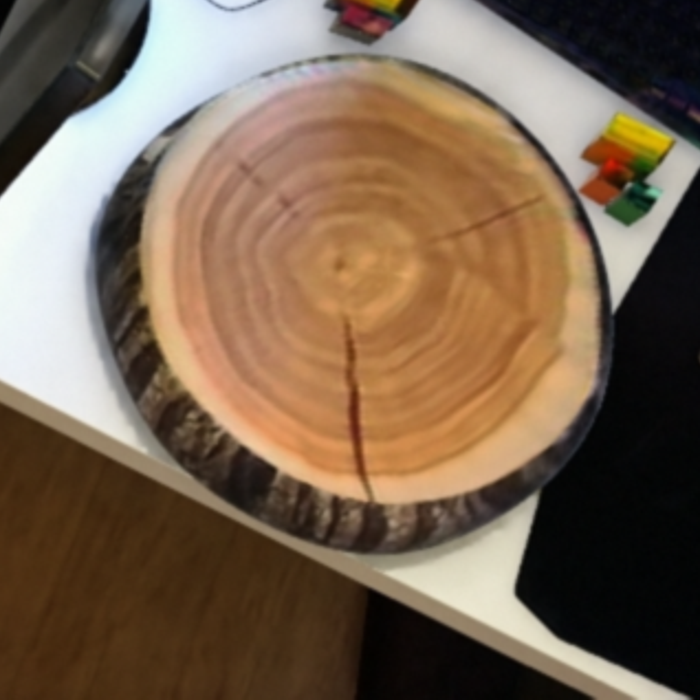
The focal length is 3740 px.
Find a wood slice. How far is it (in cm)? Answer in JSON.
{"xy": [346, 313], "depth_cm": 261.3}
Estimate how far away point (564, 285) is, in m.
2.700
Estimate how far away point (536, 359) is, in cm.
266.6
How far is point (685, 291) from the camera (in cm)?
282.3
